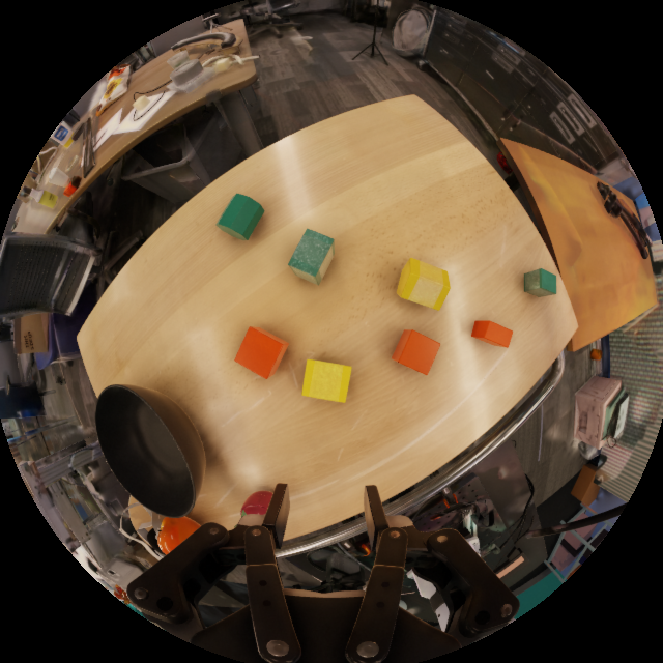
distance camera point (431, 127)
It's 224 millimeters away.
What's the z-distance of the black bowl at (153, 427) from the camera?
234 millimeters.
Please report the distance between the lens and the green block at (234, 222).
195 millimeters.
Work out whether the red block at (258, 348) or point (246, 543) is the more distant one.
The farther one is the red block at (258, 348).
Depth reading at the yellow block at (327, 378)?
It's about 197 millimeters away.
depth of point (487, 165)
That's 223 millimeters.
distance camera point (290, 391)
Looks like 232 millimeters.
